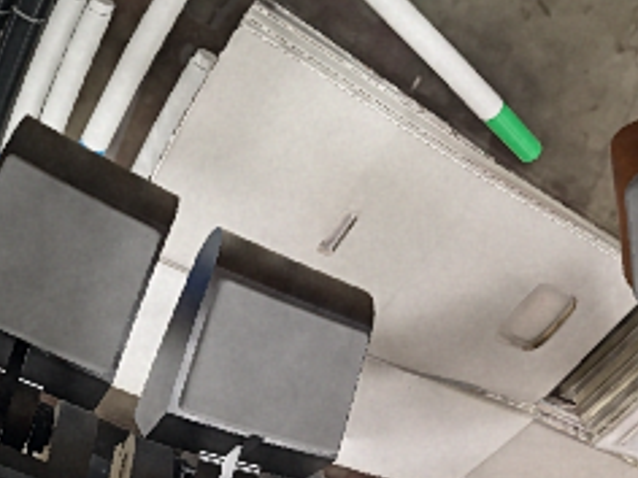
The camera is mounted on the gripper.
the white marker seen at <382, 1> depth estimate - 22.6 centimetres
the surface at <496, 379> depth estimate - 32.7 centimetres
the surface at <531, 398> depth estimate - 34.5 centimetres
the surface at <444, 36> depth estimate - 24.6 centimetres
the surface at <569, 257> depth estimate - 28.3 centimetres
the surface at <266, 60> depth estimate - 21.3 centimetres
